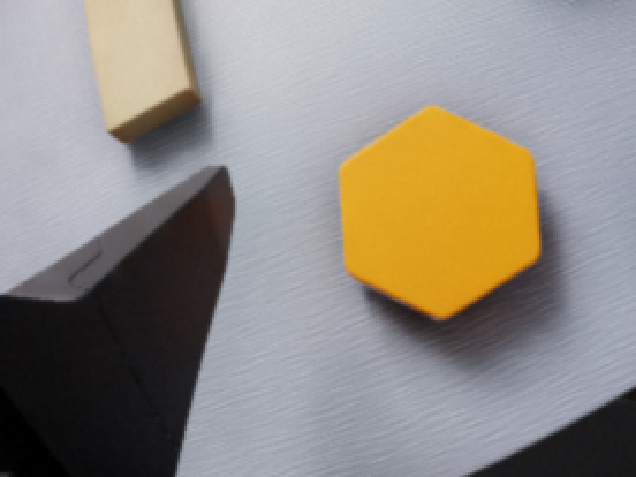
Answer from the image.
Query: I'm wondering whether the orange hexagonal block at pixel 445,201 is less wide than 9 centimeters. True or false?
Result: true
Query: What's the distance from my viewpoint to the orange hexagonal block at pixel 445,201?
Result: It's roughly 13.3 centimeters from the lens.
